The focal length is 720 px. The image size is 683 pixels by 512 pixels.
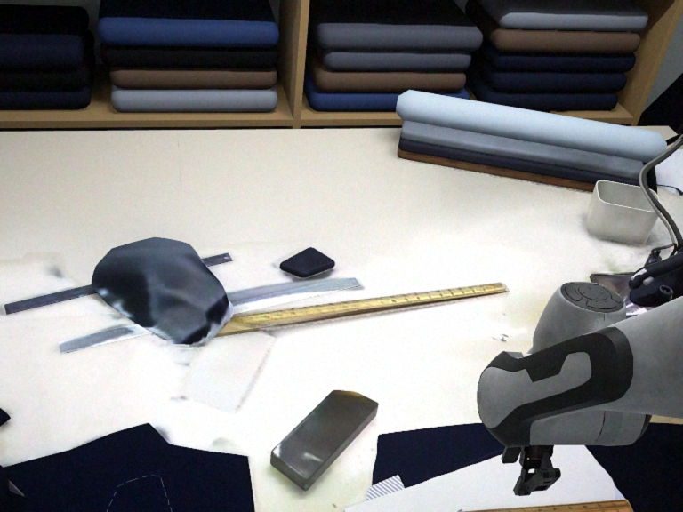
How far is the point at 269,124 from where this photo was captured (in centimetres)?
200.3

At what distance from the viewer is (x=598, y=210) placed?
1.670m

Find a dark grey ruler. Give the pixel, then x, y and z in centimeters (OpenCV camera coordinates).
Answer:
(33, 300), at (-57.8, 8.4, 134.3)

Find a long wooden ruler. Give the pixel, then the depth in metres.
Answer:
[275, 318], 1.363 metres

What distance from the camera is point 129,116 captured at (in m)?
1.927

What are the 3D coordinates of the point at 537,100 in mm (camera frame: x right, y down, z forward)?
(593, -472, 2167)

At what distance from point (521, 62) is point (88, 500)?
1.657 meters

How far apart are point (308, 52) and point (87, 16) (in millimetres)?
625

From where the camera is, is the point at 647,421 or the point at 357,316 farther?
the point at 357,316

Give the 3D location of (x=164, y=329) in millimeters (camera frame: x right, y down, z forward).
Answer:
(-322, 133, 1298)

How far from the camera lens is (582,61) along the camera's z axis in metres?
2.129

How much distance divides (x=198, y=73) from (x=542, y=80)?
1.004 metres

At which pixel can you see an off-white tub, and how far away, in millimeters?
(634,211), 1644 millimeters

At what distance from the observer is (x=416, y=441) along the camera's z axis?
118.2 centimetres

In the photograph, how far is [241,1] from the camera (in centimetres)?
199.5

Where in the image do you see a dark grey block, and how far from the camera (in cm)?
(307, 464), 108.9 cm

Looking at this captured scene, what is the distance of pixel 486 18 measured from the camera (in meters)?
2.115

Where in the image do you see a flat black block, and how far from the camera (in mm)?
[310,264], 1486 mm

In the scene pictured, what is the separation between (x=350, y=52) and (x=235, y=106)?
1.148 feet

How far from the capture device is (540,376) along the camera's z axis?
66.8 centimetres

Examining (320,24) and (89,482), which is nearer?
(89,482)

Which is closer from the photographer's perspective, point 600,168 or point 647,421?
point 647,421
